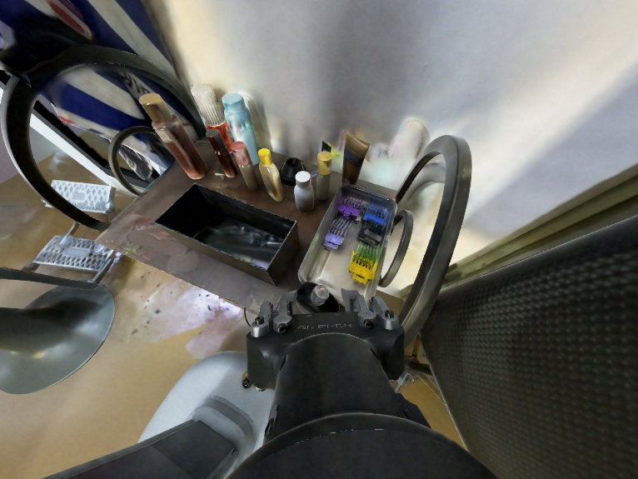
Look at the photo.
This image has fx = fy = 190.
Between pixel (77, 144) and the small white bottle located at (301, 197), how far is it? Answer in a sentence. Answer: My estimate is 144.1 cm.
Estimate the camera's range to the reddish-brown bottle located at (169, 134). Tell me briefly. Answer: About 39.7 cm.
From the camera, how far is the black storage box located at (233, 223)? Answer in a sentence. Answer: That's 43.3 cm.
